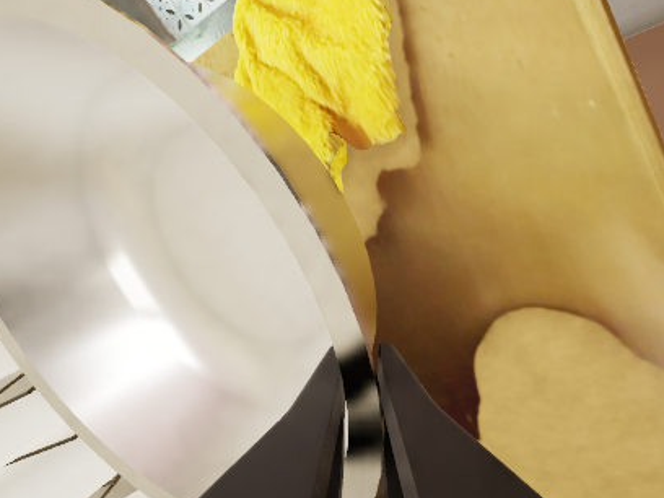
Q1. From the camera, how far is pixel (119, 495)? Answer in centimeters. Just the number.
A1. 52.7

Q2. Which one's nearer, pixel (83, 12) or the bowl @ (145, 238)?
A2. pixel (83, 12)

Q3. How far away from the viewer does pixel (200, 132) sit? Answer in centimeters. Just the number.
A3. 15.8

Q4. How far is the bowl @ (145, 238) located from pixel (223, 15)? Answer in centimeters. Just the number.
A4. 29.1

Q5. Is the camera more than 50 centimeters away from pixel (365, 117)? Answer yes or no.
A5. No.

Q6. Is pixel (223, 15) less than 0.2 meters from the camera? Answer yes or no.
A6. No.

